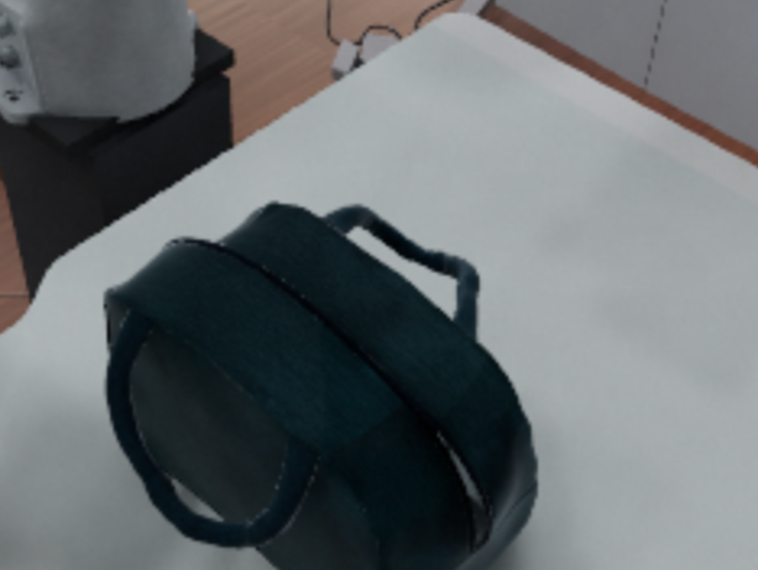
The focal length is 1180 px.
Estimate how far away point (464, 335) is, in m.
0.576
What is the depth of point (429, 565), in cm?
57.6
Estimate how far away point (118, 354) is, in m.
0.571
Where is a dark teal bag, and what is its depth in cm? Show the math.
Position in the image: (238, 344)
Endpoints: (143, 481), (495, 359)
Apparent size = √((495 − 143)² + (481 − 359)²) = 373 px
True size ≈ 18.4 cm
Depth = focal length × true size ÷ apparent size = 1180 × 18.4 ÷ 373 = 58.2 cm
